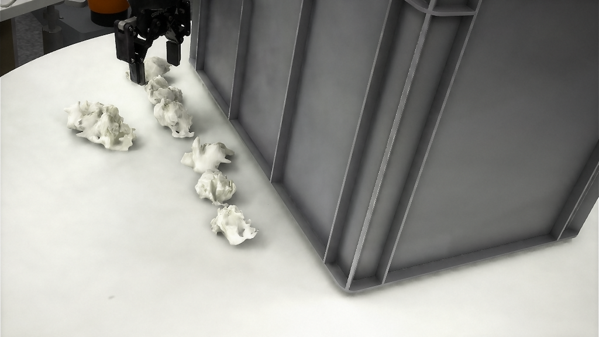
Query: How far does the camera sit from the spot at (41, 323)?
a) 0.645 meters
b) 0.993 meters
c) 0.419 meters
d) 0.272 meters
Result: a) 0.645 meters
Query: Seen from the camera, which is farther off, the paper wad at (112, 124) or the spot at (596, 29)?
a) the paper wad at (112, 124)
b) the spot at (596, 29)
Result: a) the paper wad at (112, 124)
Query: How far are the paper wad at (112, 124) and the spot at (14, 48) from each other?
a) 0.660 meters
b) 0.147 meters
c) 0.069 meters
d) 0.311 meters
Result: a) 0.660 meters
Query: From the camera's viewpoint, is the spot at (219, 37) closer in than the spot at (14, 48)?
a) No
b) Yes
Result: b) Yes
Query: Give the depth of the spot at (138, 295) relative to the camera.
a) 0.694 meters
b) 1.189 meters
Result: a) 0.694 meters
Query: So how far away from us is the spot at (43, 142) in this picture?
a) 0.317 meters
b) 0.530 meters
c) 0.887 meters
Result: c) 0.887 meters
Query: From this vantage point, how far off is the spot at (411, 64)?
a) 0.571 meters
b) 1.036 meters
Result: a) 0.571 meters
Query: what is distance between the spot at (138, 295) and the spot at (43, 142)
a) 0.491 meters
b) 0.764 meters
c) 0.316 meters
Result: c) 0.316 meters
